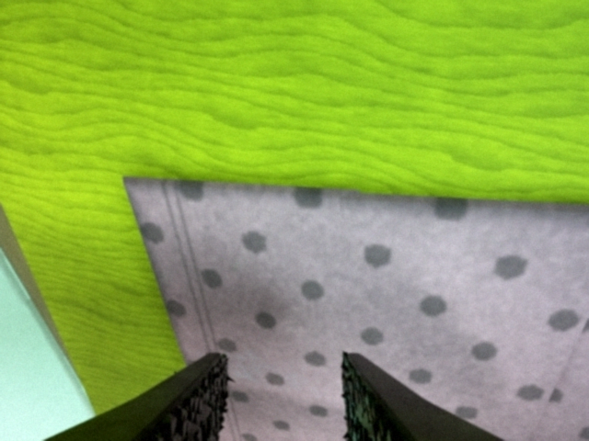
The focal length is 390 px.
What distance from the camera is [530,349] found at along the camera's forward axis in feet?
0.40

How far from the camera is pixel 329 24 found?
0.09 metres

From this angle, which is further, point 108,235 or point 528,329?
point 108,235

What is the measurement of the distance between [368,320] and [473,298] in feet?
0.11

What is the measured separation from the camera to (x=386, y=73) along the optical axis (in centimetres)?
9.1

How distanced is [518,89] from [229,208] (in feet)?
0.26

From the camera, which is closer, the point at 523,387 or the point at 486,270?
the point at 486,270

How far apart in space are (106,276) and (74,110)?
0.227ft

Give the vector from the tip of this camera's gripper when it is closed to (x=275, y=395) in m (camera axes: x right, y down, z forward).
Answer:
(-0.006, 0.040, 0.071)

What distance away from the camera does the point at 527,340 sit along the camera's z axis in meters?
0.12

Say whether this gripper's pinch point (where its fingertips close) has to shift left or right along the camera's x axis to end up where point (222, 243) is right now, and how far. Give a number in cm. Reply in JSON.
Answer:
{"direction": "left", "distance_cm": 2.1}

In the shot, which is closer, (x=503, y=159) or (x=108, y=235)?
(x=503, y=159)

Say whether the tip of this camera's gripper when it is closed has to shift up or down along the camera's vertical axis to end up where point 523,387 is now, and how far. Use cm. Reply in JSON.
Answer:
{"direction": "down", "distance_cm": 2.0}

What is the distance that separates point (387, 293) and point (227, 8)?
0.09 meters

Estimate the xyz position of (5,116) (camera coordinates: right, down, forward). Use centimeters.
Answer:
(-9.1, -3.3, 12.4)

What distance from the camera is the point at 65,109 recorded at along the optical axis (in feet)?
0.38

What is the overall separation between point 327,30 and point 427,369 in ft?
0.38

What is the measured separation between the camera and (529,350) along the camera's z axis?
12.3 centimetres

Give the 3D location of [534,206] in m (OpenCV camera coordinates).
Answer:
(0.060, -0.004, 0.098)

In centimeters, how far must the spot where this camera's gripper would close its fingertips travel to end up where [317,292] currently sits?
3.5

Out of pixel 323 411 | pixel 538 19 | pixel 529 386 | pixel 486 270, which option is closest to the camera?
pixel 538 19

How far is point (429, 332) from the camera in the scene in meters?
0.13

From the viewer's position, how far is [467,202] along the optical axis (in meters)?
0.10

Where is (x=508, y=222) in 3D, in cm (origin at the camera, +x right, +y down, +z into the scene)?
(5.5, 0.1, 10.1)

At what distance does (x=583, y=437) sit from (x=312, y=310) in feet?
0.36

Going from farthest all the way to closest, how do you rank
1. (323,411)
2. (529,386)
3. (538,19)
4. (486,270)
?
1. (323,411)
2. (529,386)
3. (486,270)
4. (538,19)

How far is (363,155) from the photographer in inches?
4.10
